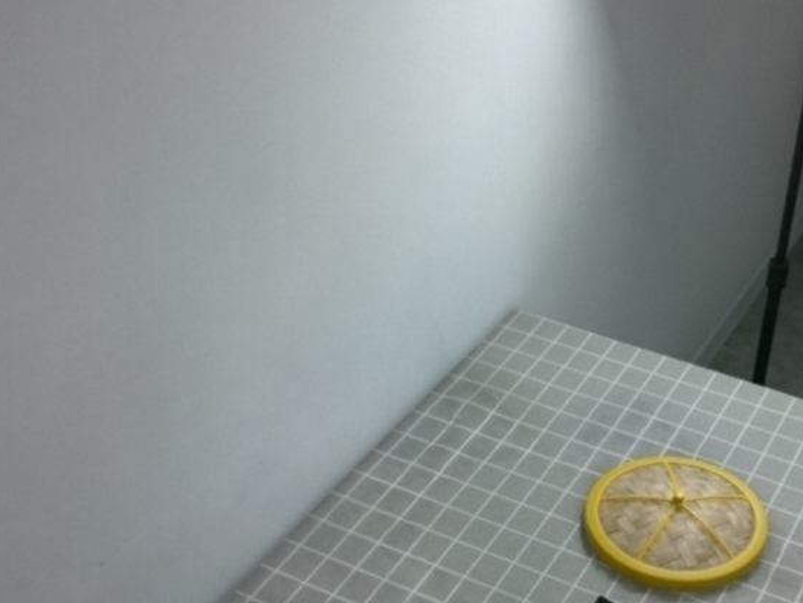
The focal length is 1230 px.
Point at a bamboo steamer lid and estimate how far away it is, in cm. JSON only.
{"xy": [634, 502], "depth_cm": 147.7}
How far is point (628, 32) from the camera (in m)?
1.931
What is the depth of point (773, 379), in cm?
300.8
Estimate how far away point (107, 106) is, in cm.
99.0
